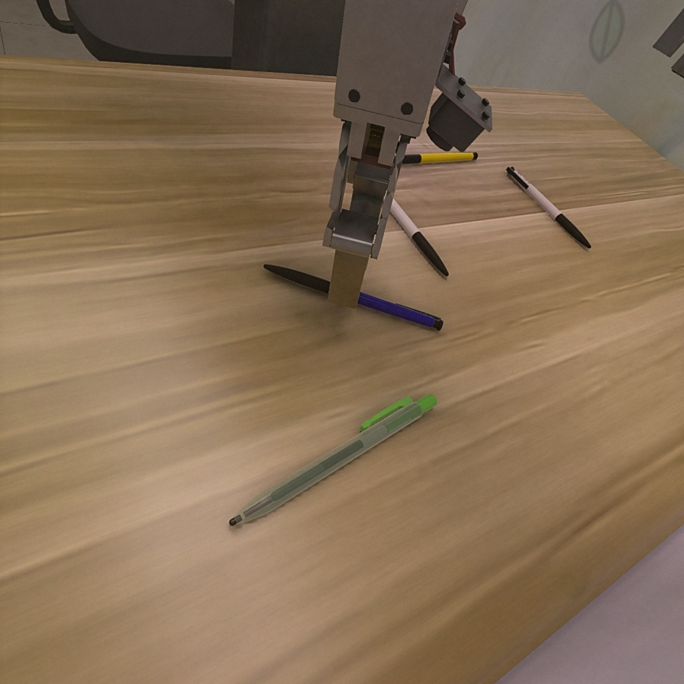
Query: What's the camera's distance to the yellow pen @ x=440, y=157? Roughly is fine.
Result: Somewhere near 19 inches.
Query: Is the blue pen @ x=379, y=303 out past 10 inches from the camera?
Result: Yep
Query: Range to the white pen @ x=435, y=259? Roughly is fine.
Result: Roughly 15 inches.
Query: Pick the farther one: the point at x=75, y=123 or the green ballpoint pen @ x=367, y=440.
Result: The point at x=75, y=123, by depth.
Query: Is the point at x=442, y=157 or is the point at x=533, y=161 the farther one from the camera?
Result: The point at x=533, y=161 is more distant.
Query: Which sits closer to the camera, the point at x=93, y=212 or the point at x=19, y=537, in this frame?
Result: The point at x=19, y=537 is closer.
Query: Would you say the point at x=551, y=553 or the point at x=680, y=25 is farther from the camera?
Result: That would be the point at x=680, y=25.
